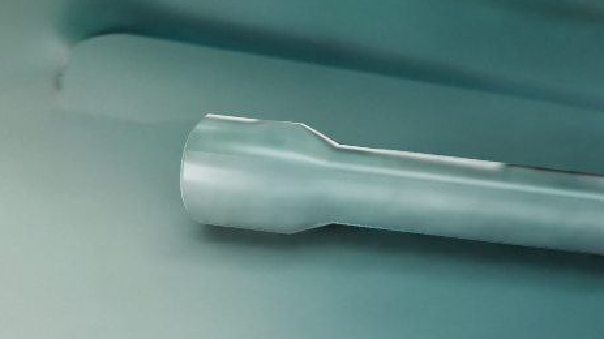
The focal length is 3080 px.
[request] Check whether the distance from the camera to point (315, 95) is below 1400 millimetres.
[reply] Yes
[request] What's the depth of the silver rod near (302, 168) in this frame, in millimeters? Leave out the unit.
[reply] 597
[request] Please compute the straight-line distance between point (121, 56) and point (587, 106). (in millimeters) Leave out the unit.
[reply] 113
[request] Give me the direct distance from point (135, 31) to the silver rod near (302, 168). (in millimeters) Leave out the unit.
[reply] 126
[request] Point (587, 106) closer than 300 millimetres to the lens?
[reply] No
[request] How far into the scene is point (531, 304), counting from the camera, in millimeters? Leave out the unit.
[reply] 575
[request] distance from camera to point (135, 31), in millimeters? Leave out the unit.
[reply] 712
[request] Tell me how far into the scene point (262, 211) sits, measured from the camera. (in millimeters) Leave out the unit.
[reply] 600
